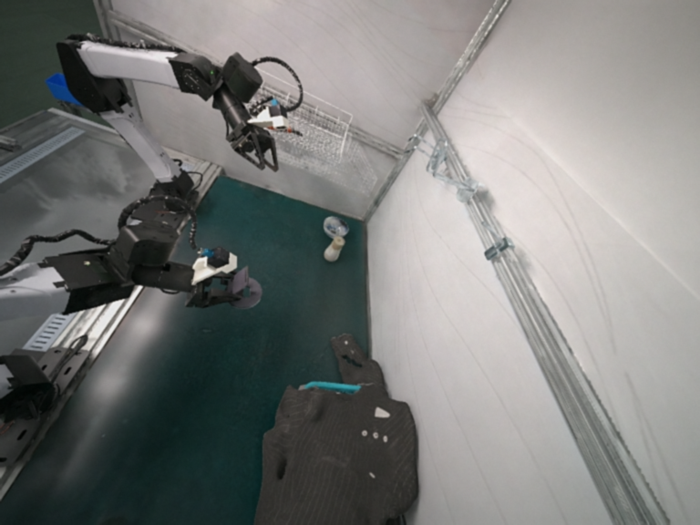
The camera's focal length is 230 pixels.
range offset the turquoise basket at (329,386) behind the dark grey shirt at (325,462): 0.12m.
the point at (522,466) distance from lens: 0.34m.
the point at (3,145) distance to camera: 0.70m.
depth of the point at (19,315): 0.29m.
